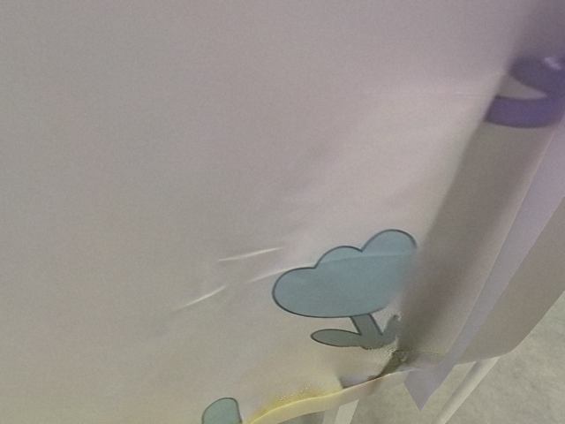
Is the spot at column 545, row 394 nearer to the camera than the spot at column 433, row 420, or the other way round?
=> The spot at column 433, row 420 sits closer.
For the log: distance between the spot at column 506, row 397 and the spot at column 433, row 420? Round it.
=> roughly 0.7 m
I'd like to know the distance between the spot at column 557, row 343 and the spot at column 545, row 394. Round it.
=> Looks like 0.2 m.
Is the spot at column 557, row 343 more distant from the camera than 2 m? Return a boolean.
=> False
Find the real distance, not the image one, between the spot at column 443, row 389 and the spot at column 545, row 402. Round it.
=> The distance is about 0.3 m.
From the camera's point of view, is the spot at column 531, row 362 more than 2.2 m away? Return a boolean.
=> False
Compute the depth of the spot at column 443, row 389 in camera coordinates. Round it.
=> It's 1.3 m away.
